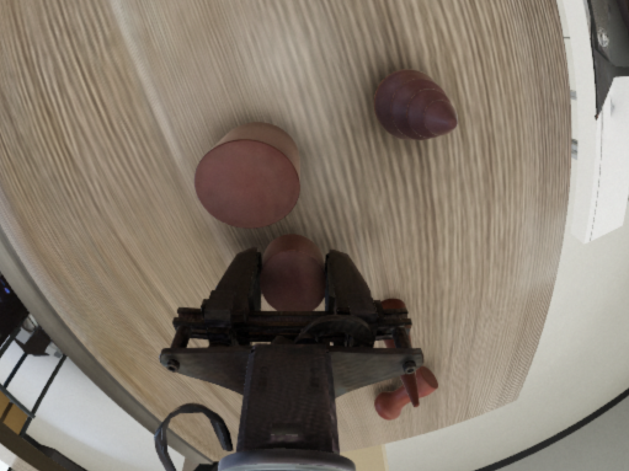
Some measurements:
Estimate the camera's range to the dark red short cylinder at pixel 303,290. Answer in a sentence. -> The dark red short cylinder at pixel 303,290 lies at roughly 6 inches from the camera.
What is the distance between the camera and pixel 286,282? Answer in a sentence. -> The camera is separated from pixel 286,282 by 6 inches.
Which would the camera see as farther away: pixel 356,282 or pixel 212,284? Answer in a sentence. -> Between pixel 356,282 and pixel 212,284, the object deeper in the scene is pixel 212,284.
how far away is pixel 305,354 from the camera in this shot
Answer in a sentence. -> Measured from the camera, pixel 305,354 is 4 inches away.
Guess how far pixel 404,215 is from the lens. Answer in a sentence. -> The camera sees pixel 404,215 at a depth of 7 inches.
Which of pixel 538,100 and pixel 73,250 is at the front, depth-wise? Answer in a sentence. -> Of pixel 538,100 and pixel 73,250, nearest the camera position is pixel 538,100.
